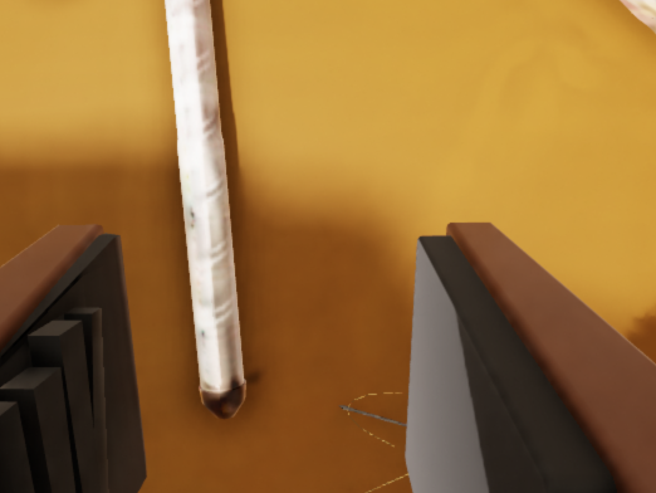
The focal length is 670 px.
Work out how far point [475, 387] is from the camera's viewpoint. Answer in a sentence.
The depth is 42 mm.

how far away is the white pen at [192, 127] from point [128, 332]
Tell me briefly.
approx 80 mm

What's the camera depth reading for the white pen at [192, 127]? Tell me briefly.
136 mm or so.

